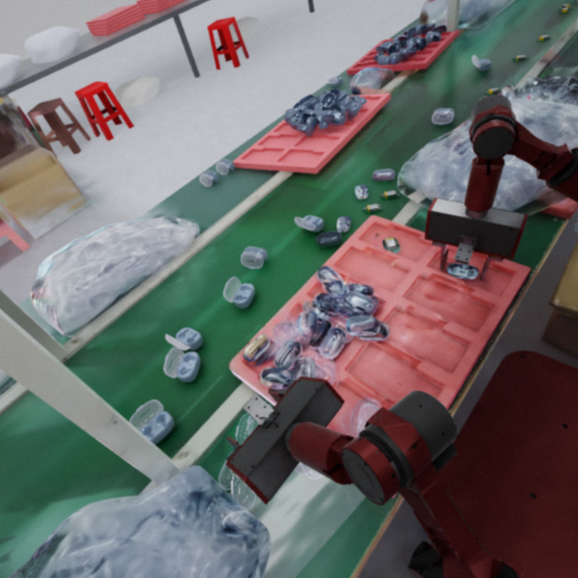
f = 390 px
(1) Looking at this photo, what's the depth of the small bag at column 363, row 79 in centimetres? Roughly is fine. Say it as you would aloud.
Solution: one hundred fifty-five centimetres
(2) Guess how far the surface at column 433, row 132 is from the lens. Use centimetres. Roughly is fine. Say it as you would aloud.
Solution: one hundred twenty-six centimetres
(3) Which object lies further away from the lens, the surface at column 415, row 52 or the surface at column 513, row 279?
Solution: the surface at column 415, row 52
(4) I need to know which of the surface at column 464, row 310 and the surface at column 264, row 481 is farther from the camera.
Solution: the surface at column 464, row 310
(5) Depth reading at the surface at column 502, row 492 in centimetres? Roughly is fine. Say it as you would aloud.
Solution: ninety centimetres
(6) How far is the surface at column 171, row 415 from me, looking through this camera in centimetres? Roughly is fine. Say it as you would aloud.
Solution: seventy-six centimetres
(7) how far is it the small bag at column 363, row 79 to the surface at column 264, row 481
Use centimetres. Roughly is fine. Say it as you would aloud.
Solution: one hundred fifty-five centimetres
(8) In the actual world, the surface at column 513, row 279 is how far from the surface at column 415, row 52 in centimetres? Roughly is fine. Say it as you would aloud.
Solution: one hundred twenty-eight centimetres
